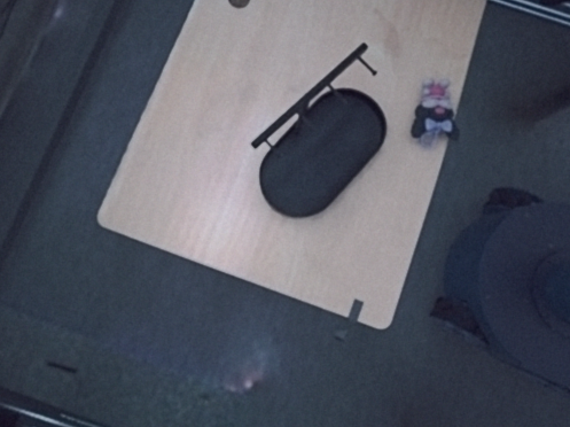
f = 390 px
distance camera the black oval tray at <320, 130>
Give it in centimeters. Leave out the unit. 79
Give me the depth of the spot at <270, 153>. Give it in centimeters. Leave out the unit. 76
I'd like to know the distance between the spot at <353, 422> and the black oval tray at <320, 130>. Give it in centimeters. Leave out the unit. 104
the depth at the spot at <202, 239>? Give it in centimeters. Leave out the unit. 74
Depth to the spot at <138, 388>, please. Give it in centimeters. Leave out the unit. 127
